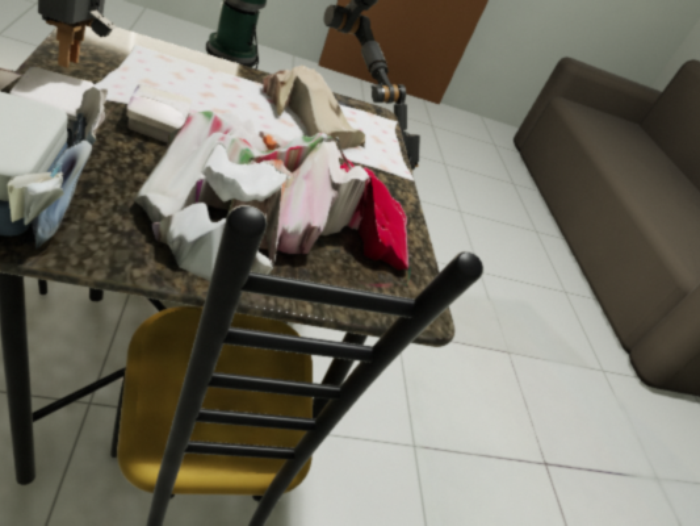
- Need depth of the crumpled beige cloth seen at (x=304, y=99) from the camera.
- It's roughly 115.7 cm from the lens.
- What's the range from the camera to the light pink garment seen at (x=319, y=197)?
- Looks like 83.5 cm.
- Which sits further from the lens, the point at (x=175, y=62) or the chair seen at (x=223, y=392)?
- The more distant is the point at (x=175, y=62).
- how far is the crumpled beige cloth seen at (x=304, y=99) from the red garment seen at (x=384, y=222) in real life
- The distance is about 39.9 cm.
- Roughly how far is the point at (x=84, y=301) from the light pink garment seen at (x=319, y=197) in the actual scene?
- Approximately 107.6 cm.
